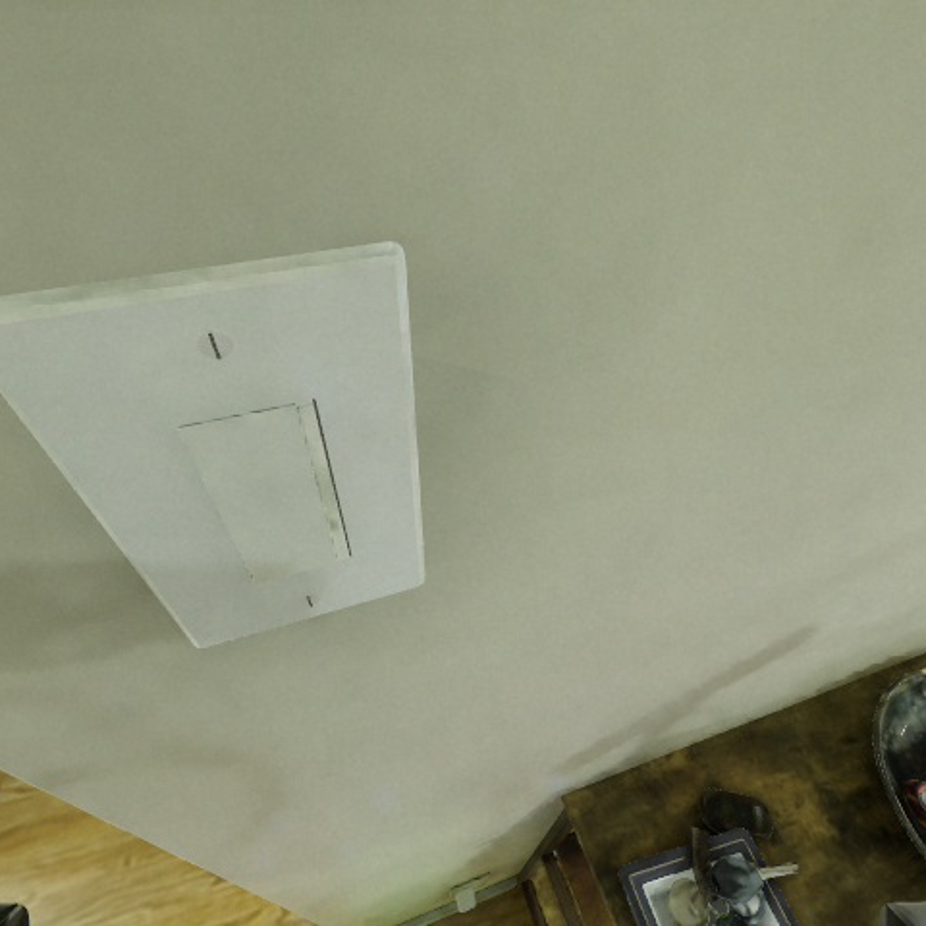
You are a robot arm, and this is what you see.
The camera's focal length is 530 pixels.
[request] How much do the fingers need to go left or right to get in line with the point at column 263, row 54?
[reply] Something like 0.029 m left.
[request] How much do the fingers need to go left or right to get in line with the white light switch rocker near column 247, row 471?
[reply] Something like 0.048 m left.
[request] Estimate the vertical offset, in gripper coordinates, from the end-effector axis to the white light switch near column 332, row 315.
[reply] Shift 0.081 m up.
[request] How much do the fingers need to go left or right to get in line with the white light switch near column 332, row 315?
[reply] Something like 0.024 m left.
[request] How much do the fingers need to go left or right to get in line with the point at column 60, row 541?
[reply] Something like 0.096 m left.
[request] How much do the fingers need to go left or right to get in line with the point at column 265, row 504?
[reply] Something like 0.047 m left.
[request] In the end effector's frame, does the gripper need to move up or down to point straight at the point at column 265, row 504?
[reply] Move up.
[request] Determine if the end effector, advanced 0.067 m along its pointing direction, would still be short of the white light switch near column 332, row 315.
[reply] no
